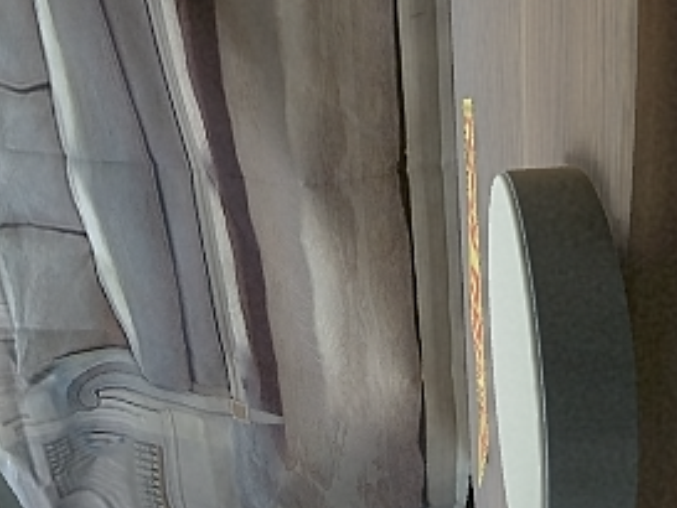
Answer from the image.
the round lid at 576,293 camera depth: 0.12 m
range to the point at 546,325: 0.11 m
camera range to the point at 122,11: 0.68 m
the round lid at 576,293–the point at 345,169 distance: 0.62 m
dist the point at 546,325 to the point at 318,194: 0.63 m
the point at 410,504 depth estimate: 0.98 m
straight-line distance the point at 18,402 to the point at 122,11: 0.61 m
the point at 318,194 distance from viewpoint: 0.74 m
